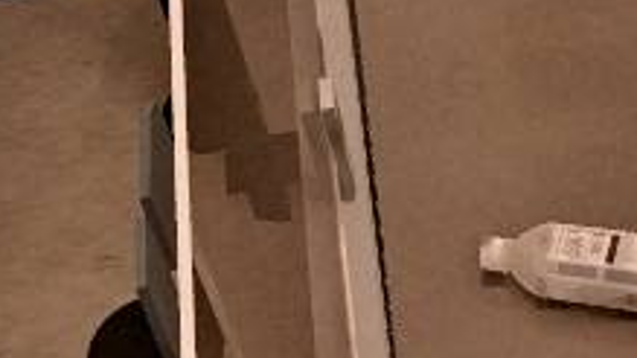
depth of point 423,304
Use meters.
Roughly 1.65 metres

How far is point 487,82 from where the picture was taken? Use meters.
Roughly 1.80 metres

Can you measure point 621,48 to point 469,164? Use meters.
Roughly 0.20 metres

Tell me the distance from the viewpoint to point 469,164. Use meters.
Roughly 1.74 metres

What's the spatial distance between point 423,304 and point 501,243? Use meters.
Roughly 0.09 metres

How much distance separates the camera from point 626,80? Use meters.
Roughly 1.77 metres

